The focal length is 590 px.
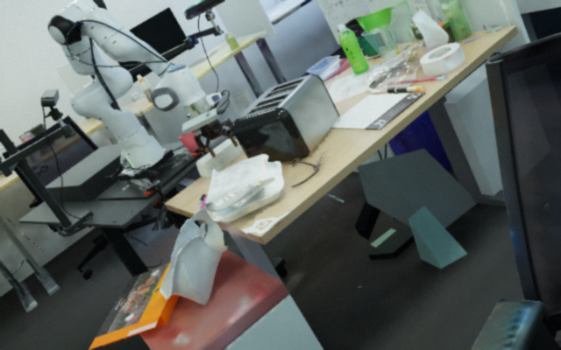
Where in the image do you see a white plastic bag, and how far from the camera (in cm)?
[250,173], 173.8 cm

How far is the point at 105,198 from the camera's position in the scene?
98.15 inches

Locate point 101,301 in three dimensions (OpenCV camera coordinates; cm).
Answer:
(-109.6, 77.4, 362.5)

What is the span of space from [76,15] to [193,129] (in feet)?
1.763

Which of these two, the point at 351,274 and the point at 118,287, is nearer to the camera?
the point at 351,274

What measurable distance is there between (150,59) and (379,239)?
1307mm

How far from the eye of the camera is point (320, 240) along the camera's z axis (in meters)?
2.969

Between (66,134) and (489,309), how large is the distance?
149.1 cm

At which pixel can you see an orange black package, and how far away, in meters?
[133,312], 1.853 meters

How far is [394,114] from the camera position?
71.76 inches

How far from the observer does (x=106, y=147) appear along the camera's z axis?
9.997 ft

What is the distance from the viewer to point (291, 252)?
300.4cm

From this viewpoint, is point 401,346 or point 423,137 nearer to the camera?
point 401,346

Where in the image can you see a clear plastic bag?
(405, 76)

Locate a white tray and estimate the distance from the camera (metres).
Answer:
(273, 196), 1.677 metres

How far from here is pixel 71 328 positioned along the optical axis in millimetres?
3495

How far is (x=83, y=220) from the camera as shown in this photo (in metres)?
2.372

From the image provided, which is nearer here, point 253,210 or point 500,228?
point 253,210

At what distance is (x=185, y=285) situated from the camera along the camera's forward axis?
5.593 ft

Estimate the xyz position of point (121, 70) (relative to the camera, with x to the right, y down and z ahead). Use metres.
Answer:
(-0.607, -0.400, 2.263)

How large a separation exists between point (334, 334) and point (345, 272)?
1.266 feet
